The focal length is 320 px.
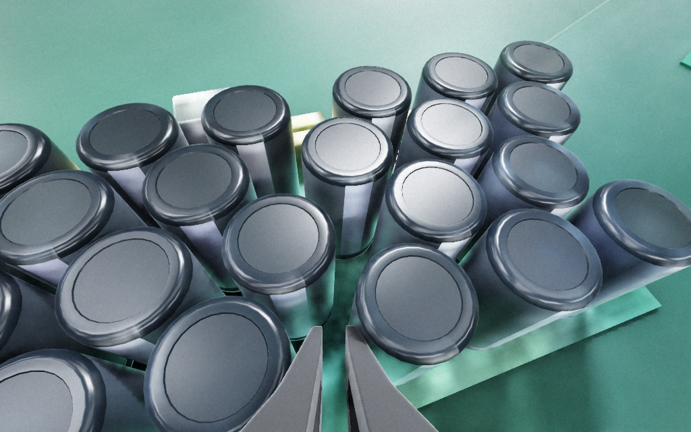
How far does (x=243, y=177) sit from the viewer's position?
0.363ft

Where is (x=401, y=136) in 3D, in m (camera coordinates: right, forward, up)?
(0.027, 0.153, 0.038)

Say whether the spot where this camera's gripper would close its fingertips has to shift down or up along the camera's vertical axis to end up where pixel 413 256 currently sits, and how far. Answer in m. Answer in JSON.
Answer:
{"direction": "up", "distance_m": 0.028}

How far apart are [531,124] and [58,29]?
367 mm

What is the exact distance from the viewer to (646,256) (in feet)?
0.337

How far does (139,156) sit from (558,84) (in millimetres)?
183

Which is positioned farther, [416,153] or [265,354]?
[416,153]

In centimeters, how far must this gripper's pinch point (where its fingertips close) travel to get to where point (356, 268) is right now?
6.2

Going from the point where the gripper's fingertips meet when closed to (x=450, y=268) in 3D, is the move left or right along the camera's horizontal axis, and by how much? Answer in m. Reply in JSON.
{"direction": "right", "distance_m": 0.035}

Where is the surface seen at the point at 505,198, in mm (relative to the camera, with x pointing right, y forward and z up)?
(59, 119, 7)

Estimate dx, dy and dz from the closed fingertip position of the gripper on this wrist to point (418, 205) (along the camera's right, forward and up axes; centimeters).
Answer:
(2.8, 0.4, 4.4)

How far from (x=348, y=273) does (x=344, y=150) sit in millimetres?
68

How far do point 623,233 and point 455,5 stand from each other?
1.032 ft

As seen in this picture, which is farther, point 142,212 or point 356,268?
point 356,268

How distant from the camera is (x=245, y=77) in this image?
24.8 centimetres

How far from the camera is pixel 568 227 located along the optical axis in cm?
10.6

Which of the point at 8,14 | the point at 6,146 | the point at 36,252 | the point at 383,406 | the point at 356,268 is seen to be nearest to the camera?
the point at 383,406

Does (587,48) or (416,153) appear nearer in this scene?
(416,153)

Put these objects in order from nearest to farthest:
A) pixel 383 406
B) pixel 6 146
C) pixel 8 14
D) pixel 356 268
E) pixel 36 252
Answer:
pixel 383 406
pixel 36 252
pixel 6 146
pixel 356 268
pixel 8 14

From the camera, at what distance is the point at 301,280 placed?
0.092 meters

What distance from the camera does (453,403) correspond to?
0.136 metres

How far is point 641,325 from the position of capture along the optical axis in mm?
158

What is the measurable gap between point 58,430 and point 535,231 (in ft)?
0.446

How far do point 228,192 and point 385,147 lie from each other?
5.9cm

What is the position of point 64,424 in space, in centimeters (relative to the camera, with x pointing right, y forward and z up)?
(-6.2, 7.1, -4.6)

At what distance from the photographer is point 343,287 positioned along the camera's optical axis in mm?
158

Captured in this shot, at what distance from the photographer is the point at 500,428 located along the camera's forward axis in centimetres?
13.2
